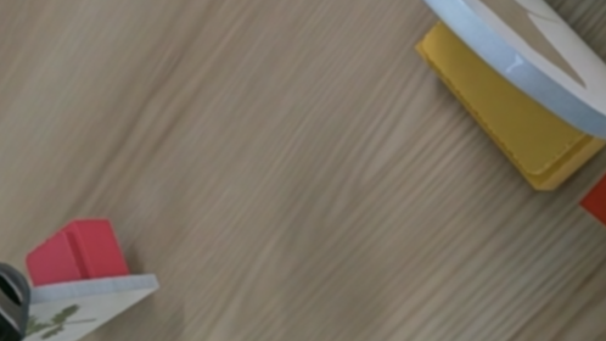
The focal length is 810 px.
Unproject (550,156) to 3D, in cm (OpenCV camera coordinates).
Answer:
(7.5, -0.4, 24.2)

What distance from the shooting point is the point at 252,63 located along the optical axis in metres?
0.33

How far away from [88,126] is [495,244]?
20.4 cm

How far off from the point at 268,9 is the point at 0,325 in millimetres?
158

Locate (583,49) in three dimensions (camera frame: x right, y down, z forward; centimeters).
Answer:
(8.6, -3.7, 24.7)

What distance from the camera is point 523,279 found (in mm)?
271

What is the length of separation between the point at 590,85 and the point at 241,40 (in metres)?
0.17

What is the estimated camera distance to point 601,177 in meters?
0.26

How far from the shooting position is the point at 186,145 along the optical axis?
35.2 cm

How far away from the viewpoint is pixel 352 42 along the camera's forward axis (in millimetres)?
309

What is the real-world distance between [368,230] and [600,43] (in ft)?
0.35

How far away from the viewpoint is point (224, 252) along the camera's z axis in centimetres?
34.0

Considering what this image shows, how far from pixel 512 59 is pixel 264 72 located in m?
0.17

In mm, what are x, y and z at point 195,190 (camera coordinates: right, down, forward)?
(-46, 9, 349)

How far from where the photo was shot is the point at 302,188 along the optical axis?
0.32m

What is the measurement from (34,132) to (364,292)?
0.641ft

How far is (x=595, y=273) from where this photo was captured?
0.26m

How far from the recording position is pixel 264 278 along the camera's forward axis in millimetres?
328
